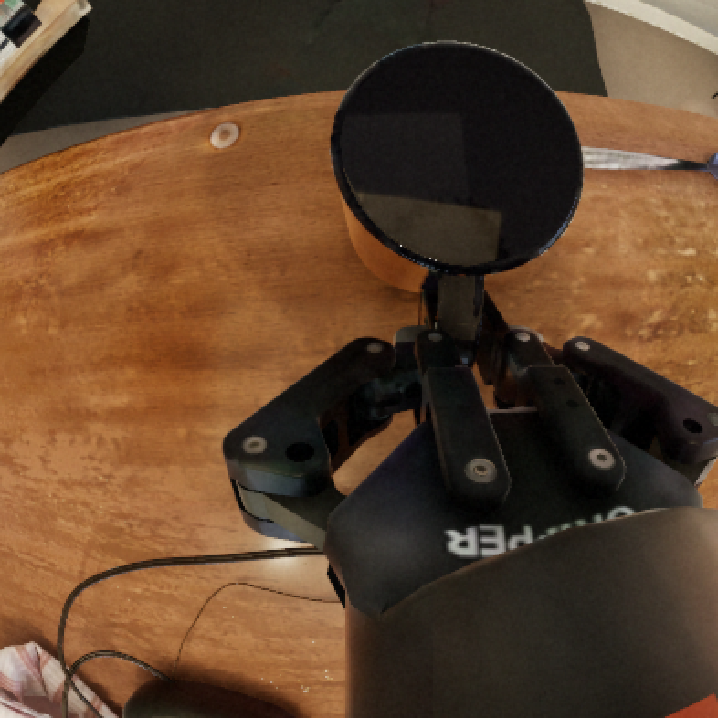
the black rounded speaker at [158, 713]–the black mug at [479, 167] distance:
34.2 cm
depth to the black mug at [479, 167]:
11.6 cm
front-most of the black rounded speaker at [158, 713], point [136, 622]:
the black rounded speaker at [158, 713]
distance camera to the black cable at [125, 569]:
19.4 cm
